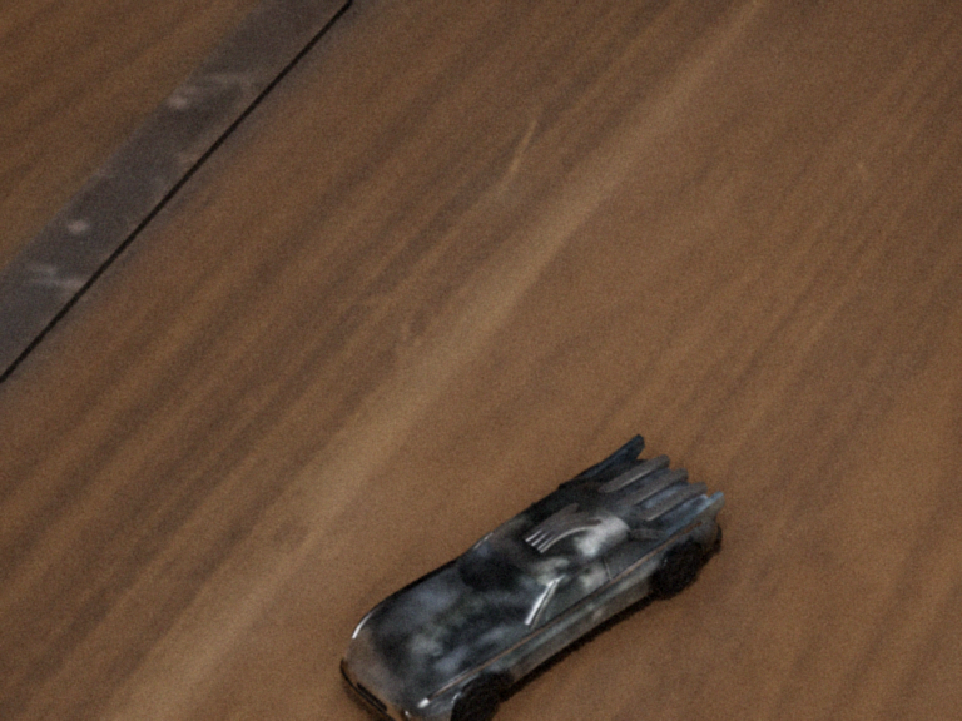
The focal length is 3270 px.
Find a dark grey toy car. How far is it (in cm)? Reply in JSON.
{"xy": [537, 610], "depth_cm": 56.7}
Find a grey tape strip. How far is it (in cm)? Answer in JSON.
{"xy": [62, 252], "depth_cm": 66.8}
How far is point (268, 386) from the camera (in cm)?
63.7
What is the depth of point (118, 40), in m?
0.729
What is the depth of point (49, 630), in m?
0.588
